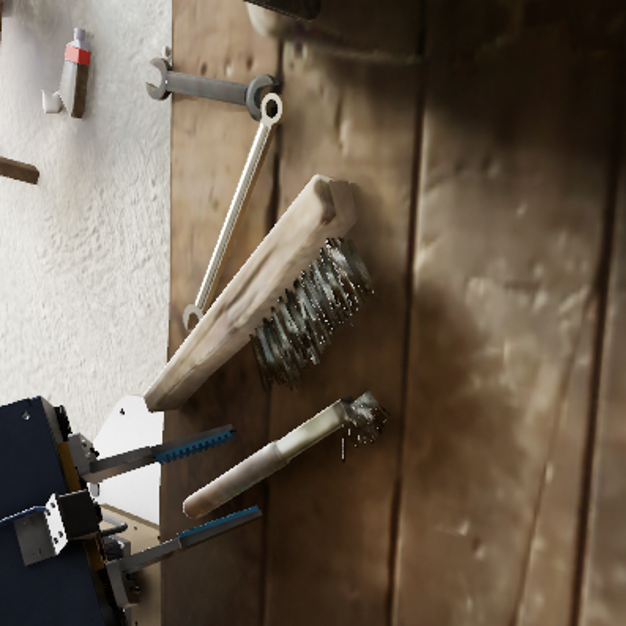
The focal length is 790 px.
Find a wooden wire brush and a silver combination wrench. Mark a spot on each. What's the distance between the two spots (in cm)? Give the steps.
Wooden wire brush: pixel (320, 218), depth ≈ 41.5 cm
Silver combination wrench: pixel (212, 270), depth ≈ 50.4 cm
Difference in the image plane ≈ 8.1 cm
Depth difference = 50.4 − 41.5 = 8.9 cm
Total distance = √(difference in the image plane² + depth difference²) = √(8.1² + 8.9²) = 12.0 cm
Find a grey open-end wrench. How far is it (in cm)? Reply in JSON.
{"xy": [175, 85], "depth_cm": 51.5}
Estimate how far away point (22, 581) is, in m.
0.43
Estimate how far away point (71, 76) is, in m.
1.92
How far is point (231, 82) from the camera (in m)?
0.48
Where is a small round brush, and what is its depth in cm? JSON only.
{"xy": [328, 420], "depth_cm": 43.8}
